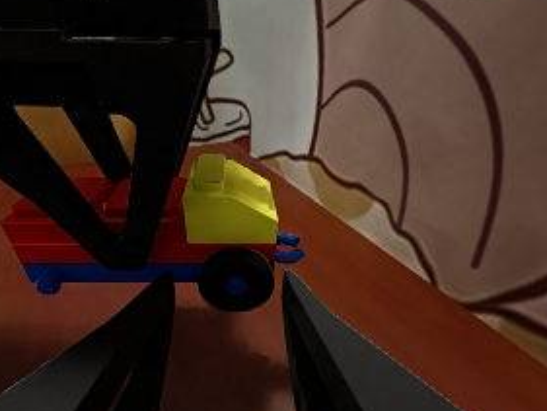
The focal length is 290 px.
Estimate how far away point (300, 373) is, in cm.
9.0
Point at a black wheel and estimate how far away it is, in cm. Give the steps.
Pixel: (240, 260)
Edge pixels: (196, 279), (273, 279)
Size in pixels = 273 - 196 = 77 px
Real size ~ 2.7 cm
Distance = focal length * real size / size in pixels = 290 * 2.7 / 77 = 10.2 cm
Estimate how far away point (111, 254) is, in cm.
10.0
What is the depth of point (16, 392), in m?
0.051
